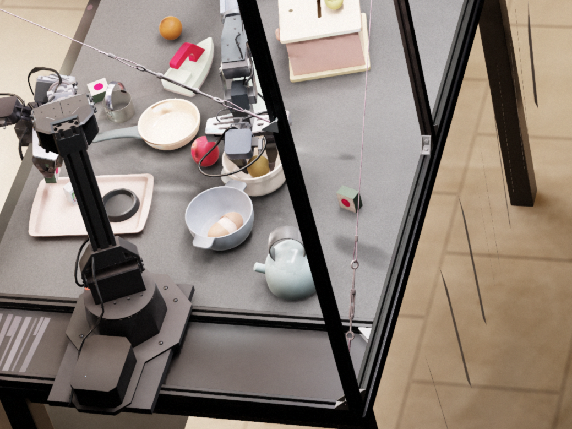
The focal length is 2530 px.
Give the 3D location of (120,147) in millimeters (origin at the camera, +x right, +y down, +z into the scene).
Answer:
(-304, -122, 4630)

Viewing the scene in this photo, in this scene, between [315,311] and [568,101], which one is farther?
[568,101]

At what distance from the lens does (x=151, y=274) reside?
425.4cm

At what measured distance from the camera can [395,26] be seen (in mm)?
4712

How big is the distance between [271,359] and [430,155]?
1.635 ft

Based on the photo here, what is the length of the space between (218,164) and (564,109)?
124.6 centimetres

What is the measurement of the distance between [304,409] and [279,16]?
0.84m

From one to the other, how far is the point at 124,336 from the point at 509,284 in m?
1.25

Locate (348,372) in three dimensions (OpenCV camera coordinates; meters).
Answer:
(0.100, 0.251, 4.019)

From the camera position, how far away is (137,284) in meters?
4.22

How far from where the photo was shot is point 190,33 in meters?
4.80

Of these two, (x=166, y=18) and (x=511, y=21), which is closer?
(x=166, y=18)

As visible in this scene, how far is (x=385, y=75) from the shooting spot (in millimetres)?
4630

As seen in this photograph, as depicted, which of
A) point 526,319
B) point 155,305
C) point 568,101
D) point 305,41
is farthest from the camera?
point 568,101

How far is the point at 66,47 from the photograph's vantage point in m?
5.99

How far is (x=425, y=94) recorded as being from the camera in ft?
14.39

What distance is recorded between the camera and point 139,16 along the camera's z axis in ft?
15.96
